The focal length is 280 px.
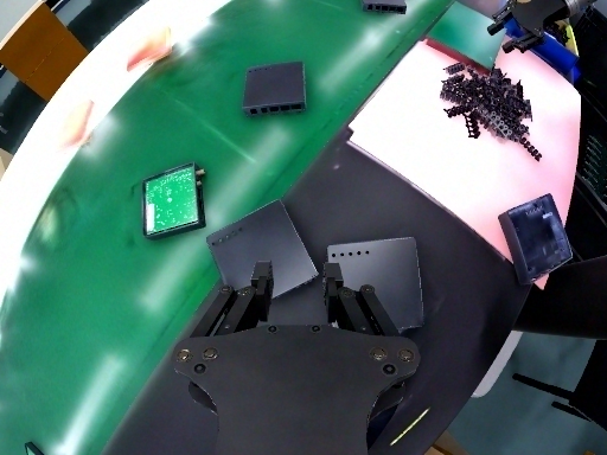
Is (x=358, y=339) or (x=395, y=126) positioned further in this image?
(x=395, y=126)

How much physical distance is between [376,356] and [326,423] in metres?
0.03

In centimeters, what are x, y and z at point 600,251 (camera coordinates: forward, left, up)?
(56.3, -102.9, -8.4)

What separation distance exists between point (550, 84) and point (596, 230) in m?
0.53

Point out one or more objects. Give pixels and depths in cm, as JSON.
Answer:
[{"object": "green circuit board", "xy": [164, 194], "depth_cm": 43.0}, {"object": "black housing", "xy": [530, 231], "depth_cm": 32.8}, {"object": "green slab", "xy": [472, 36], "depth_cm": 40.8}]

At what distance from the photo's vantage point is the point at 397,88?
409mm

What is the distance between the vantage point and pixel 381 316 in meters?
0.11

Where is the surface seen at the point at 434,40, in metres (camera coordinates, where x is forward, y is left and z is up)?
(0.413, -0.254, 0.362)

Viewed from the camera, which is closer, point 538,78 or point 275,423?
point 275,423

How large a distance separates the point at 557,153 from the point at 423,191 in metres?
0.32

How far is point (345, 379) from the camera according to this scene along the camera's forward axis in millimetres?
79

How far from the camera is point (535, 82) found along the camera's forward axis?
1.303 feet

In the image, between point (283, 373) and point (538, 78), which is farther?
point (538, 78)

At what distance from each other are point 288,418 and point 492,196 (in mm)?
417

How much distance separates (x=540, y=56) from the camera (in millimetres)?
420

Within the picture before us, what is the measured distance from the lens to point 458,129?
0.38 m

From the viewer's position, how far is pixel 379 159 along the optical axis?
0.38 metres

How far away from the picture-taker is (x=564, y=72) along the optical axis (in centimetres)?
40.0
